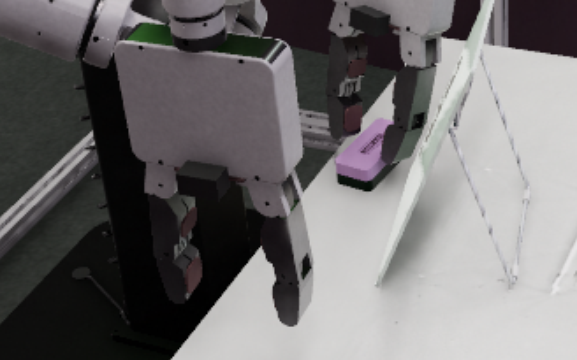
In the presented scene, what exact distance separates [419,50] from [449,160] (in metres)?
0.186

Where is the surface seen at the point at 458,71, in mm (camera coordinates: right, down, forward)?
(182, -117, 1591)

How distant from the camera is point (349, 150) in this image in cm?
176.1

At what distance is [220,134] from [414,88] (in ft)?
1.369

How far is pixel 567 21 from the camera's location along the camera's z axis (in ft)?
9.508

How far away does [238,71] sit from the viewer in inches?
49.53

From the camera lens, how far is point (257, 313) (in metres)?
1.580

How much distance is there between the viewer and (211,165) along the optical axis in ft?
4.356

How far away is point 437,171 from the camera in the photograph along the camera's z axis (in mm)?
1764

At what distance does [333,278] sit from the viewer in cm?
161.6

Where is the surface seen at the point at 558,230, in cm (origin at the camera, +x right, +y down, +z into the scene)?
(30.0, 5.7, 164.6)

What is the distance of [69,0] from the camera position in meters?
1.420

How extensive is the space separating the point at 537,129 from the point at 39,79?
171.4 centimetres

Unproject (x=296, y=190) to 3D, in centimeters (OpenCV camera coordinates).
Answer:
(0.7, 0.9, 134.8)

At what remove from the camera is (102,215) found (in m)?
2.852
